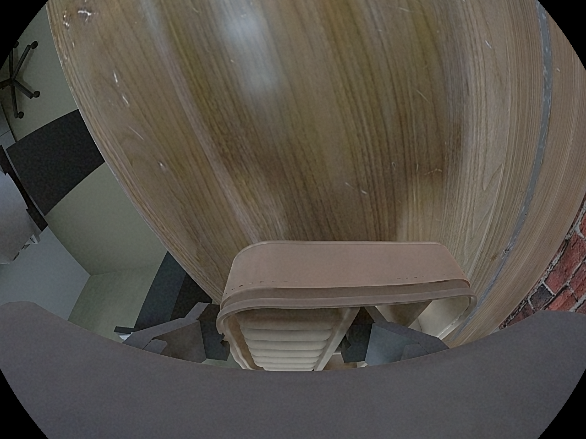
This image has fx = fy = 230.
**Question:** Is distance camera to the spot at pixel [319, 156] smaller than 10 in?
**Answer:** Yes.

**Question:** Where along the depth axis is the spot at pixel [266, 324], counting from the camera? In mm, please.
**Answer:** 69

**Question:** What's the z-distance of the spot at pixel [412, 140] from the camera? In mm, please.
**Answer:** 157

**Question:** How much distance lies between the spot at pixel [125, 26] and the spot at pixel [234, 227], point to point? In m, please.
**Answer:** 0.209

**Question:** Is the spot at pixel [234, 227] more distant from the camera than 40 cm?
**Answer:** No.

